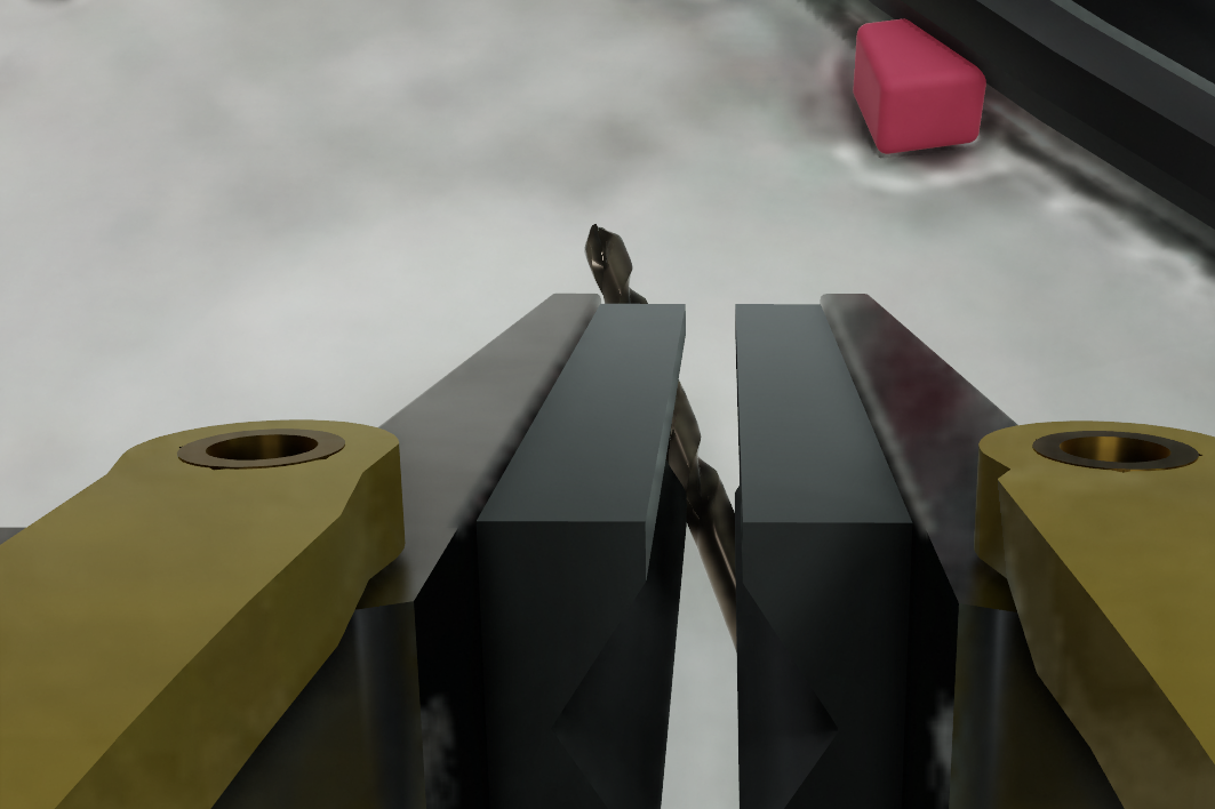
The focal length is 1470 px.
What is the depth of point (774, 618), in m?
0.066
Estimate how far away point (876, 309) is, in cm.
12.0
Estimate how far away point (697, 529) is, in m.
0.132
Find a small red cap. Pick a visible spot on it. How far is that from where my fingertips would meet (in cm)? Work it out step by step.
Where the fingertips would meet: pixel (710, 420), depth ≈ 13.0 cm
Small red cap: pixel (890, 55), depth ≈ 24.1 cm
Ahead = object depth − fingertip depth = 24.1 − 13.0 = 11.1 cm
Right of the fingertips ≈ 2.8 cm
Down from the fingertips ≈ -6.7 cm
Distance = √(ahead² + right² + down²) = √(11.1² + 2.8² + (-6.7)²) = 13.3 cm
